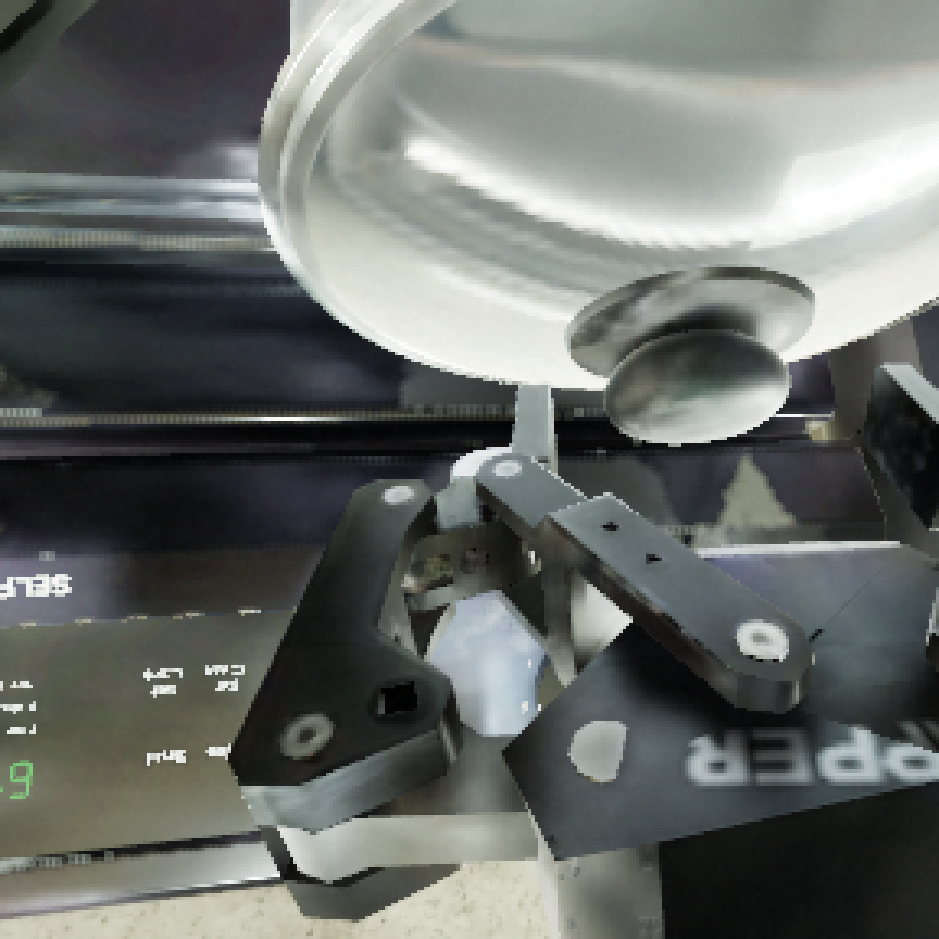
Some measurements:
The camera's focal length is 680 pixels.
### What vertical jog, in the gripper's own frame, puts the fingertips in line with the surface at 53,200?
Up by 2.4 centimetres

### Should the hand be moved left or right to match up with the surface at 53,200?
Left

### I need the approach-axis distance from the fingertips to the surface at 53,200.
14.0 centimetres

